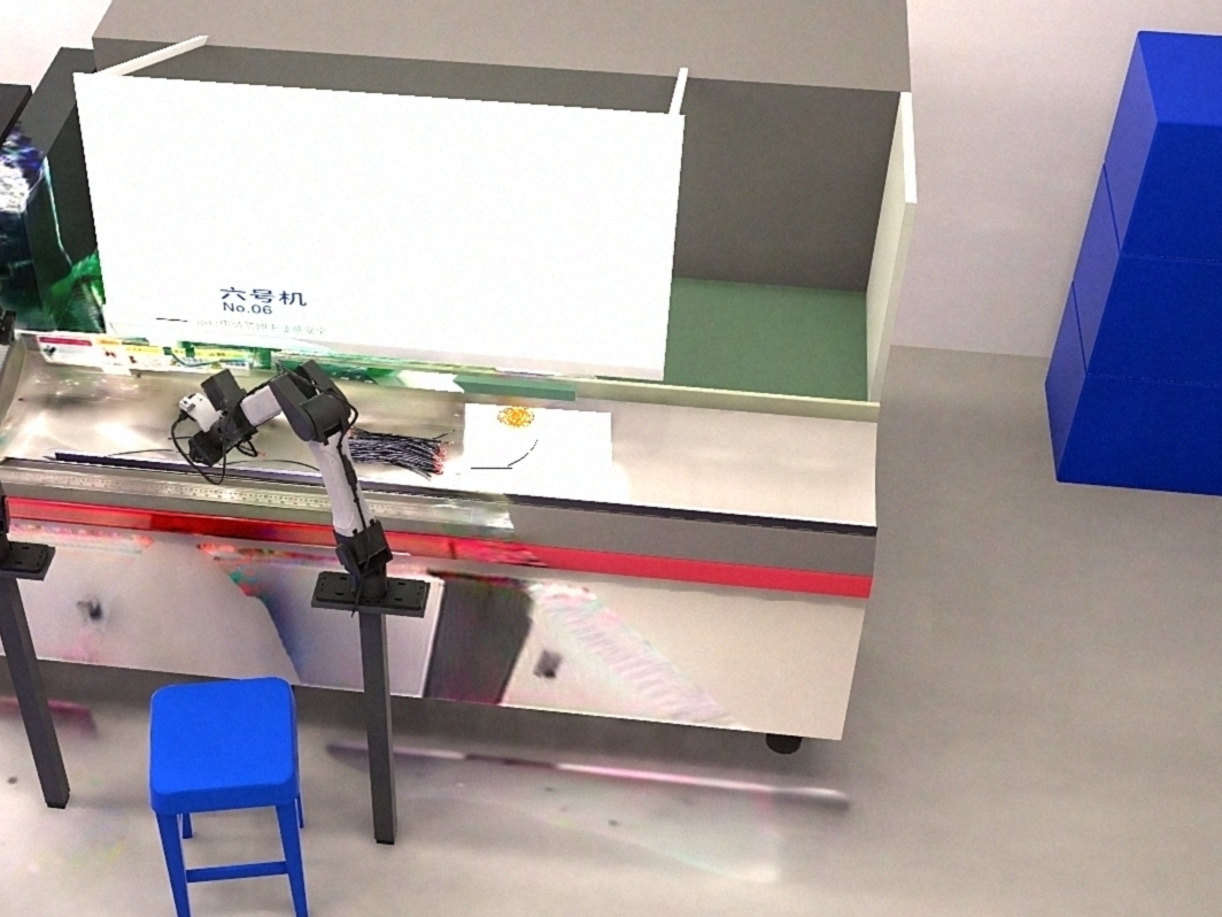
How much distance separates the camera from the white paper sheet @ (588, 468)?

Estimated at 12.2 feet.

the depth at the blue stool?

11.6 feet from the camera.

The length of the white paper sheet is what?

1.0 feet.

Say how far the blue stool @ (257, 756) is from the white paper sheet @ (588, 468).

~2.8 feet

